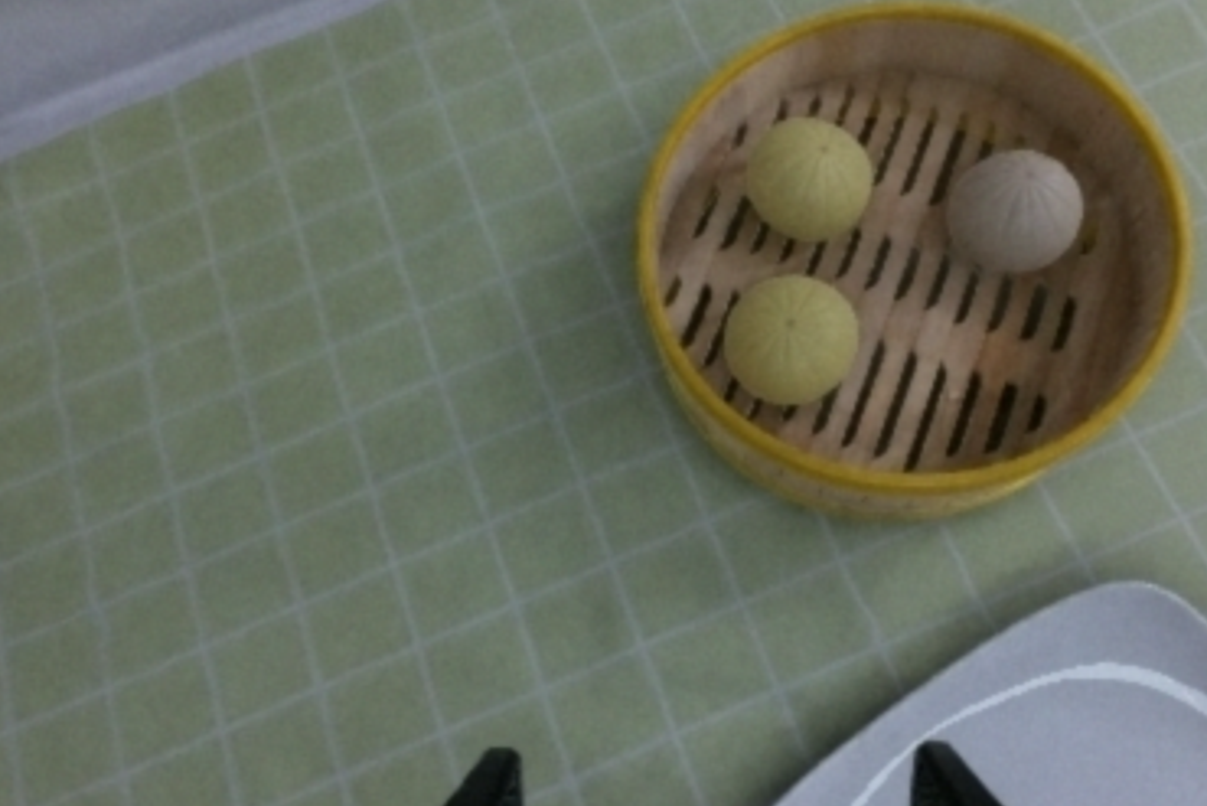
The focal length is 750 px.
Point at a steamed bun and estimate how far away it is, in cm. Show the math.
Pixel: (1045, 200)
Endpoints: (1014, 150), (1014, 270)
Apparent span = 270 - 150 = 120 px
Real span: about 4.8 cm
Depth = focal length * real span / apparent span = 750 * 4.8 / 120 = 30.0 cm
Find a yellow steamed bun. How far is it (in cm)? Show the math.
Pixel: (787, 347)
Endpoints: (724, 339), (857, 339)
Apparent span = 857 - 724 = 133 px
Real span: about 5.4 cm
Depth = focal length * real span / apparent span = 750 * 5.4 / 133 = 30.5 cm
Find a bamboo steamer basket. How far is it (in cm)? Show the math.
Pixel: (1136, 269)
Endpoints: (656, 340), (1173, 168)
Apparent span = sqrt((1173 - 656)^2 + (340 - 168)^2) = 545 px
Real span: about 21.8 cm
Depth = focal length * real span / apparent span = 750 * 21.8 / 545 = 30.0 cm
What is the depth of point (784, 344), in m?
0.295
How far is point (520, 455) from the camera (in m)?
0.356
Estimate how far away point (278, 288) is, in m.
0.390
